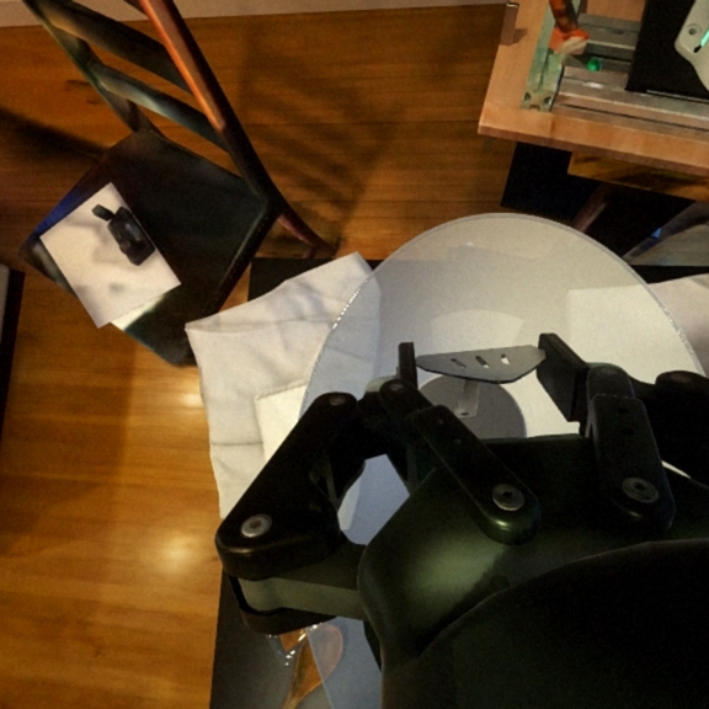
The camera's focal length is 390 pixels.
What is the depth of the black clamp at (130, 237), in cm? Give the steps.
Physical span ≈ 13.6 cm
Opposite edges: (109, 209), (146, 259)
Span in pixels = sqrt((146 - 109)^2 + (259 - 209)^2) = 62 px
Depth = focal length * physical span / span in pixels = 390 * 13.6 / 62 = 85.5 cm
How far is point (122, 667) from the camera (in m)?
1.242
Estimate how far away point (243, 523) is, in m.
0.077
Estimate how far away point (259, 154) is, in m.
1.373
